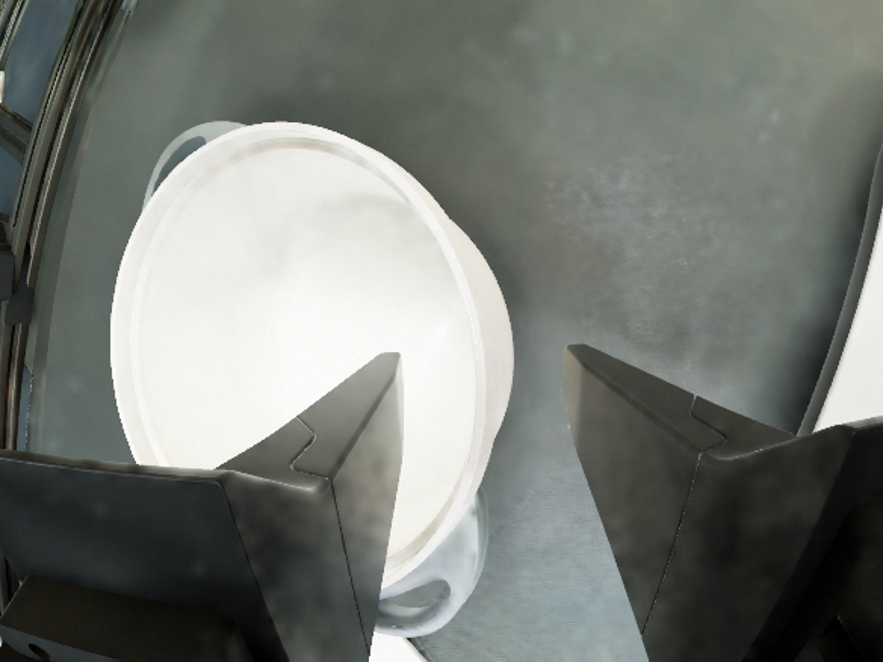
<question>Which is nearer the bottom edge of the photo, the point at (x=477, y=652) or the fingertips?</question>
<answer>The point at (x=477, y=652).</answer>
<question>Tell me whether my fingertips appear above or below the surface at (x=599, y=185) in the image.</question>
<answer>Below.</answer>
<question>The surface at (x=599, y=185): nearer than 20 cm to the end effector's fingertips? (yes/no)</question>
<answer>Yes.</answer>
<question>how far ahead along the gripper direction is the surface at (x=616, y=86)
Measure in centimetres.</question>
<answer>Roughly 6.0 cm.</answer>
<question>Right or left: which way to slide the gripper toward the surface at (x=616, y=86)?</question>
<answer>Right.</answer>
